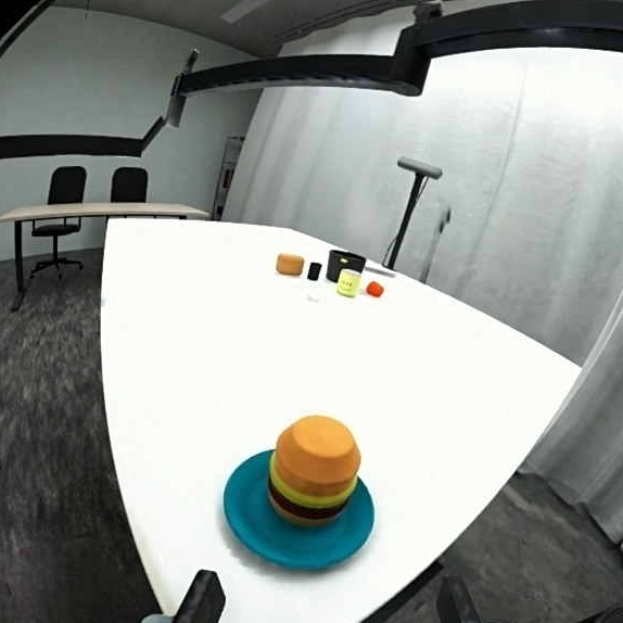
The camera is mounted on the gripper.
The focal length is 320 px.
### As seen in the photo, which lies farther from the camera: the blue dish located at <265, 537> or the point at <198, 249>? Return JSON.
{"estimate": "point at <198, 249>"}

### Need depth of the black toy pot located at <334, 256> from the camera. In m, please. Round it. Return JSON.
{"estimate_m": 0.74}

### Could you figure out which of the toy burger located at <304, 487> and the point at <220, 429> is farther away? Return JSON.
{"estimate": "point at <220, 429>"}

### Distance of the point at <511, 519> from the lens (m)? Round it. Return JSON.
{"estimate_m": 0.99}

